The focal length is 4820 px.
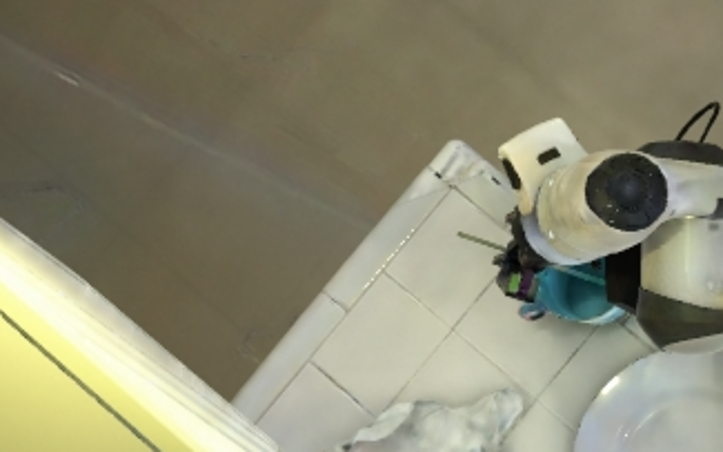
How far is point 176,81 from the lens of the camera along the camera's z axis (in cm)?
580.4

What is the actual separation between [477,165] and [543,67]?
41.14 inches

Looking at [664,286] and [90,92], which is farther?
[90,92]

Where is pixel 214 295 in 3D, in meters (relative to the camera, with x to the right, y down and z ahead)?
(-0.174, 0.082, 5.707)

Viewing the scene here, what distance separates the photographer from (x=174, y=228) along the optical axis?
18.861 feet

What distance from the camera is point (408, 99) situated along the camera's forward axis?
18.698ft

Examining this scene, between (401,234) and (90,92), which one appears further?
(90,92)

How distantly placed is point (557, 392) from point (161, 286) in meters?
1.277

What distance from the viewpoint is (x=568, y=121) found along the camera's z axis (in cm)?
562.5

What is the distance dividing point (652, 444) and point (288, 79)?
138.2cm

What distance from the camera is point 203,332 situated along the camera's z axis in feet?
18.693

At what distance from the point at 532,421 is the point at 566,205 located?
1.301 ft

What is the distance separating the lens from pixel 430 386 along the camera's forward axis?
15.006 ft

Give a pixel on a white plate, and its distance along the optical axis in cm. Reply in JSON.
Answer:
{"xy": [664, 419], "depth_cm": 448.1}

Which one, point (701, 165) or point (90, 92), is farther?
point (90, 92)

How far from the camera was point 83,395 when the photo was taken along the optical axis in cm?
314.9

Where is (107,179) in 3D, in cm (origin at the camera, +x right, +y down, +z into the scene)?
(-30.5, -5.6, 579.6)

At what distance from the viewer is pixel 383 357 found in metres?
4.598
